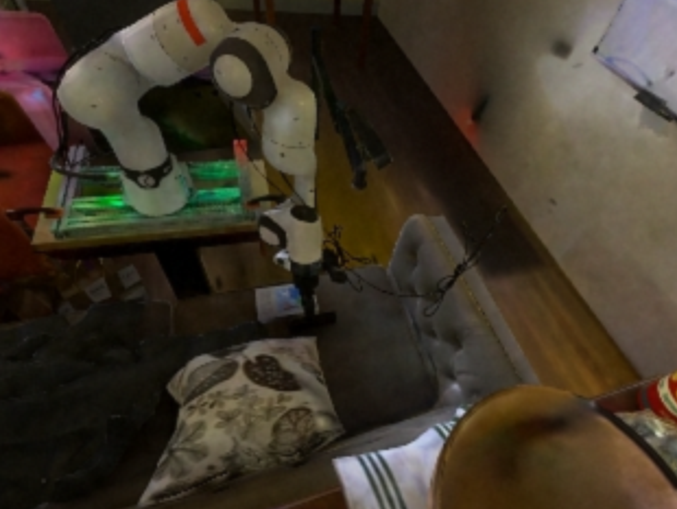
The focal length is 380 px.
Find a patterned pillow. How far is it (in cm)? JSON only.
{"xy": [267, 420], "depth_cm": 83.2}
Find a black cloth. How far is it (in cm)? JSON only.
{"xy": [49, 418], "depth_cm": 93.9}
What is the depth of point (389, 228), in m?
2.24
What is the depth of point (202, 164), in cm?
117.1
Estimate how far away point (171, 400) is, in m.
1.07
